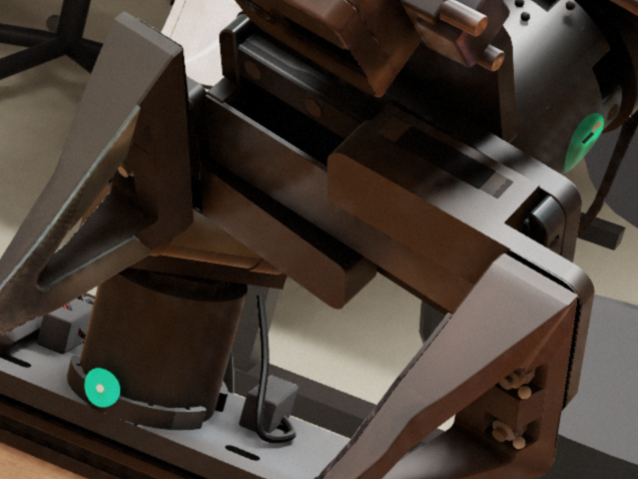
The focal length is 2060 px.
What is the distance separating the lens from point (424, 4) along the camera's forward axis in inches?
17.19

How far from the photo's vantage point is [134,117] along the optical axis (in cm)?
50.0

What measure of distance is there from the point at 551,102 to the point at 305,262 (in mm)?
76

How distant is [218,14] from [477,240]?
34.7 cm

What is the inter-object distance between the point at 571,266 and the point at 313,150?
9.8cm

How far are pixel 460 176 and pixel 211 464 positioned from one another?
0.396 metres

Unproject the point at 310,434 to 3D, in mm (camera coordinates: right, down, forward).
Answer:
(-3, 85, 899)

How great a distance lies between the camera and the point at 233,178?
54.0 centimetres

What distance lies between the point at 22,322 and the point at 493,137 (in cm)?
12.4

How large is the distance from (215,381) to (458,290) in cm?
38.5

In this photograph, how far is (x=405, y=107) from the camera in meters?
0.494

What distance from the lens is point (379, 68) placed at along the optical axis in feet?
1.496

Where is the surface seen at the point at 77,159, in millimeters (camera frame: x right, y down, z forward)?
(-59, -19, 498)

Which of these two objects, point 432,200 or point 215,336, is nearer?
point 432,200

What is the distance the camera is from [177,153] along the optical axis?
0.530 m

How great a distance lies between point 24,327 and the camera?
89.7cm

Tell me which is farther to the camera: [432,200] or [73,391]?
[73,391]

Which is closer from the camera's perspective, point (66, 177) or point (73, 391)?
point (66, 177)

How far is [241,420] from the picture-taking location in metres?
0.885

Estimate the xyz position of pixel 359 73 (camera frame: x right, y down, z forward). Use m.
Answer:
(0.009, -0.037, 0.462)

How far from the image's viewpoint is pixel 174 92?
51.2 cm
